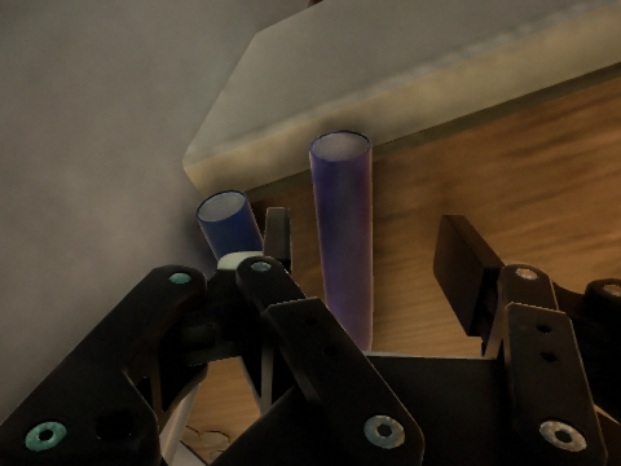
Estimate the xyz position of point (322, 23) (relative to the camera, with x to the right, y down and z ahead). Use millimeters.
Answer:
(6, -96, 240)

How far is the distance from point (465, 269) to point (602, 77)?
0.213 ft

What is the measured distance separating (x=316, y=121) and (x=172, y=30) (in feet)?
0.281

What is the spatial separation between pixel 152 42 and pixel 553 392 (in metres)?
0.178

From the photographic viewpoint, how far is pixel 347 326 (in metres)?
0.195

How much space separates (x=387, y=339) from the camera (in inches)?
8.88

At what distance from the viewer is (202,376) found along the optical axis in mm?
123

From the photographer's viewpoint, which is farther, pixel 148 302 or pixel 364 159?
pixel 364 159

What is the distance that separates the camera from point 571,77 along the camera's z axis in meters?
0.150

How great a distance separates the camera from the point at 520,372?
0.087m

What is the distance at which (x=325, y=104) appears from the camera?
0.168 metres

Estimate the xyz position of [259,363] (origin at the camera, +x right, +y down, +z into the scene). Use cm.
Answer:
(-1.2, 3.1, 12.5)

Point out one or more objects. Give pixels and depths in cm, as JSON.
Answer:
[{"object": "purple marker", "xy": [335, 192], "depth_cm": 15.6}]

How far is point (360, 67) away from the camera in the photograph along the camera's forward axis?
0.177 metres

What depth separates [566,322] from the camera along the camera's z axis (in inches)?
4.00

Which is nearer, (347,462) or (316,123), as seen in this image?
(347,462)

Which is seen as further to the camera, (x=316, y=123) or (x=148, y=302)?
(x=316, y=123)

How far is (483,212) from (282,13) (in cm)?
23.2
